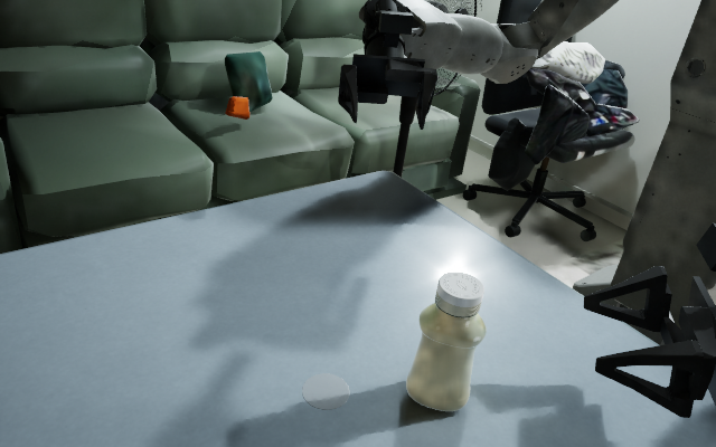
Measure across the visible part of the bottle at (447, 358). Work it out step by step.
Physical size ~ 5.3 cm
Edges: (416, 351), (473, 364)
Size in the image = sqrt((473 - 416)**2 + (364 - 351)**2) = 58 px
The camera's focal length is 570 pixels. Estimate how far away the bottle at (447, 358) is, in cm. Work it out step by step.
Depth = focal length * physical size / size in the image = 570 * 5.3 / 58 = 52.1 cm
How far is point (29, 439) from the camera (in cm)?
48.1
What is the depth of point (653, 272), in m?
0.555
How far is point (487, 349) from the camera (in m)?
0.634
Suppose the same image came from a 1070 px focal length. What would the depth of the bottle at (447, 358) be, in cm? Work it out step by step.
Depth = focal length * physical size / size in the image = 1070 * 5.3 / 58 = 97.8 cm
